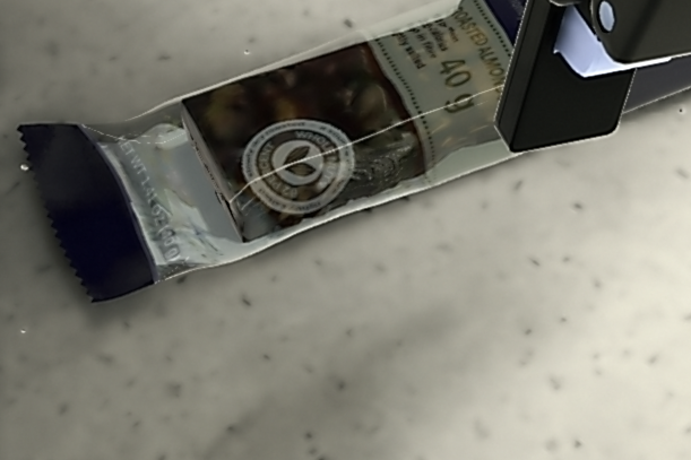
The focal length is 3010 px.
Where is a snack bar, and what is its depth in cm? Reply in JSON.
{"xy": [423, 90], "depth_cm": 55.7}
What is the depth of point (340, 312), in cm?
54.9
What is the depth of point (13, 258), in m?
0.557
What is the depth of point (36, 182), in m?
0.568
